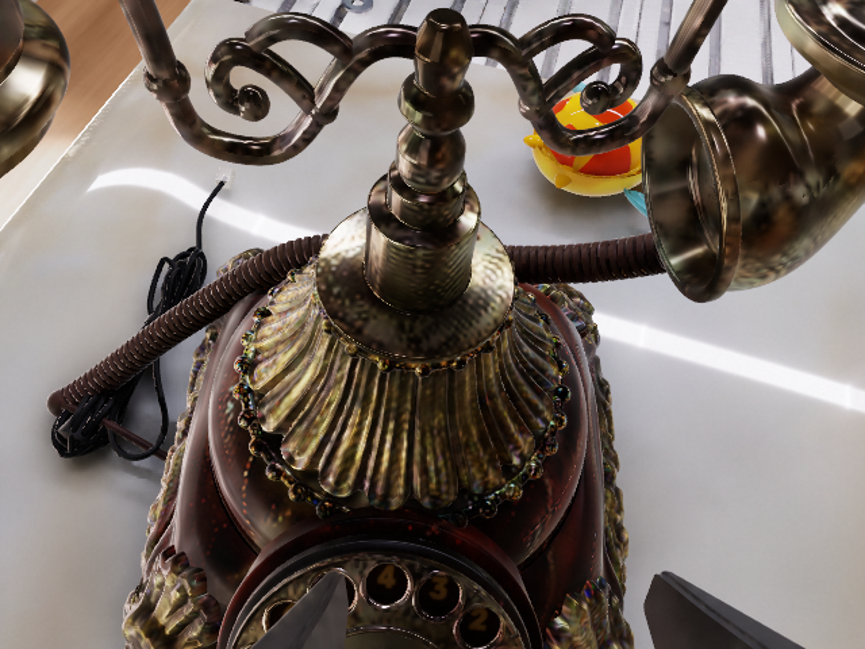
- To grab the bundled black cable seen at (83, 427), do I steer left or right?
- Left for the bundled black cable seen at (83, 427).
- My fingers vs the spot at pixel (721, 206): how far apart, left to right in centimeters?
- Should be 4cm right.
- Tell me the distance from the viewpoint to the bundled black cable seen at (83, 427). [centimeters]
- 27cm, roughly.
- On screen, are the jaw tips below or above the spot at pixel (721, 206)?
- In the camera image, the jaw tips are below the spot at pixel (721, 206).
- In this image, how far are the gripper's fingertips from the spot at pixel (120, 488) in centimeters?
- About 22cm from the spot at pixel (120, 488).
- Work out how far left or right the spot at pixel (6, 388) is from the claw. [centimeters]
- I'd say 21cm left.
